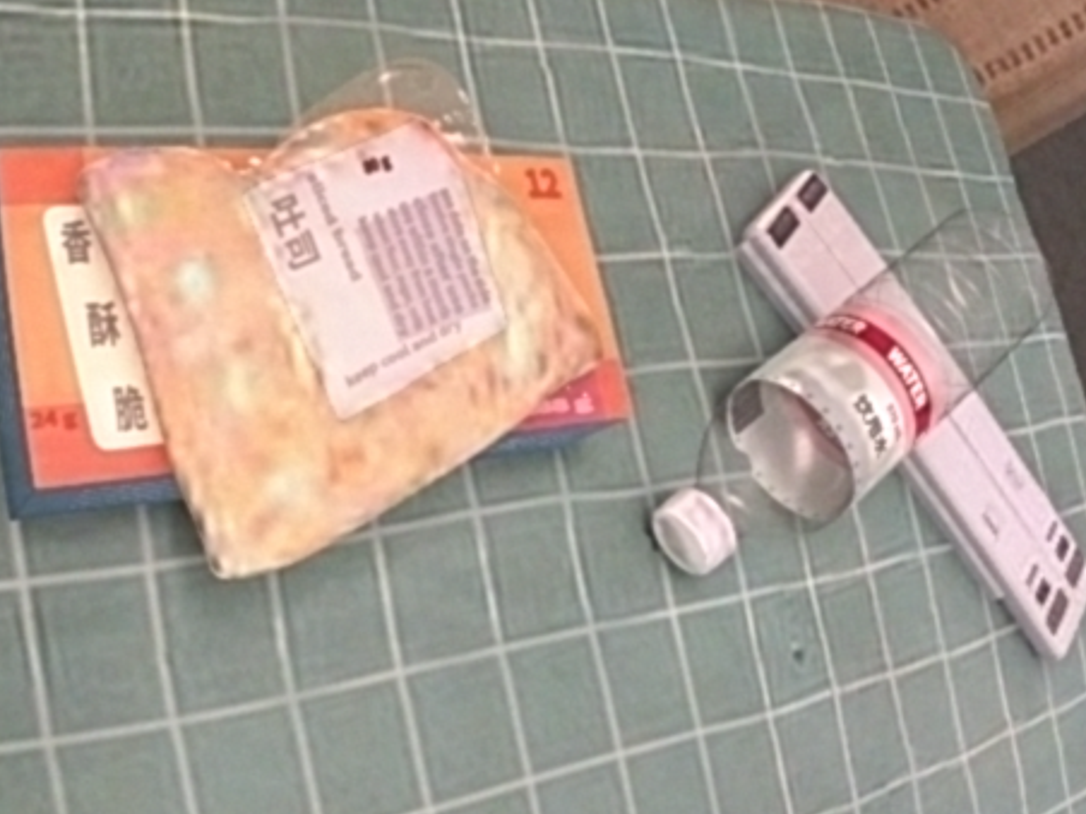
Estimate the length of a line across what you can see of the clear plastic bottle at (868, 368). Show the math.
True size ≈ 6.2 cm
Edges: (826, 315), (924, 438)
Size in pixels = √((924 - 826)² + (438 - 315)²) = 157 px
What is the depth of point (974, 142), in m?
0.65
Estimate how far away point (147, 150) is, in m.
0.33
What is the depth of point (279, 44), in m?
0.43
